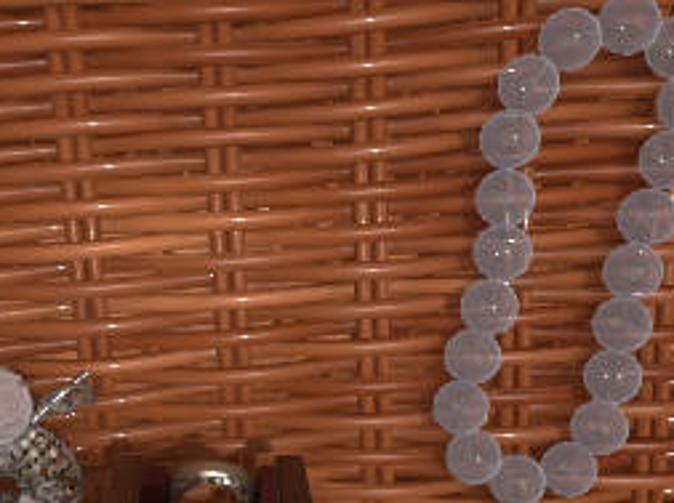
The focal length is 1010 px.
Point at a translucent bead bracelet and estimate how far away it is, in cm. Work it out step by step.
Location: (662, 46)
Opposite edges: (490, 226), (663, 274)
Span in the image = √((663 - 490)² + (274 - 226)²) = 180 px
Physical span ≈ 2.4 cm
Depth = focal length · physical span / span in the image = 1010 · 2.4 / 180 = 13.5 cm
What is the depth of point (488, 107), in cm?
14.5
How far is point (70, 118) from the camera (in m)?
0.140
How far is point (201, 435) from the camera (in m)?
0.158
